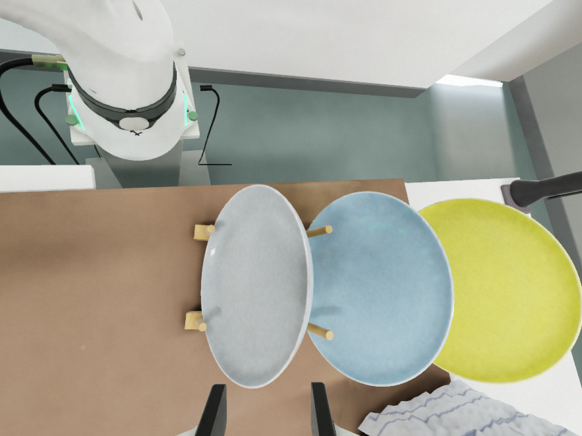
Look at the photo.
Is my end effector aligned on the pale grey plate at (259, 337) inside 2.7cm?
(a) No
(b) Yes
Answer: a
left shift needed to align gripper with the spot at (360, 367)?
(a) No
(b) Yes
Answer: a
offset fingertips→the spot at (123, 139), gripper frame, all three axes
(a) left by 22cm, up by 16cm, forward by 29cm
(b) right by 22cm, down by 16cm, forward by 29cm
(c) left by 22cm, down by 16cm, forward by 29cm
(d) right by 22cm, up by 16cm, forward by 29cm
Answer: a
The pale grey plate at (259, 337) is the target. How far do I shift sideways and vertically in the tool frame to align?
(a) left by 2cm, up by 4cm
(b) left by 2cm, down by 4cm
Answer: b
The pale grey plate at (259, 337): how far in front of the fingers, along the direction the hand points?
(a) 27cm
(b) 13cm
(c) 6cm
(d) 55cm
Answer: b
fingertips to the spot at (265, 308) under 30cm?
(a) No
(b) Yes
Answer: b
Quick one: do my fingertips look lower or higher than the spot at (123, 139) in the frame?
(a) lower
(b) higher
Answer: a
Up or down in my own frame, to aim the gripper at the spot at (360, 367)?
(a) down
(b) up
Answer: a
